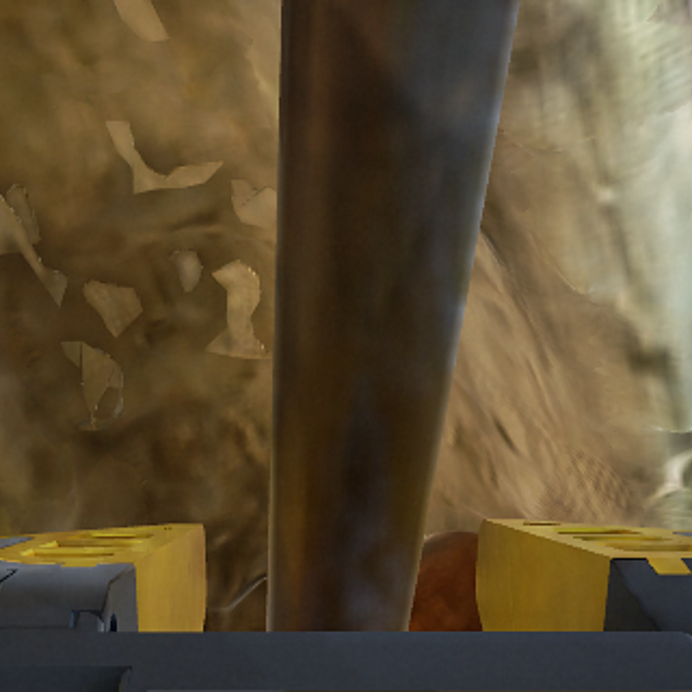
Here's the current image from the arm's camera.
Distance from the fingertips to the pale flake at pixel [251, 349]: 7.0 cm.
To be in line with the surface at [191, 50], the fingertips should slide 2.7 cm left.
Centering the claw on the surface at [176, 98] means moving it 3.1 cm left and 7.2 cm up.
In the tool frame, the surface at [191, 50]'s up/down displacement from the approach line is 8.1 cm up.
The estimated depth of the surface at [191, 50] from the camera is 19.9 cm.
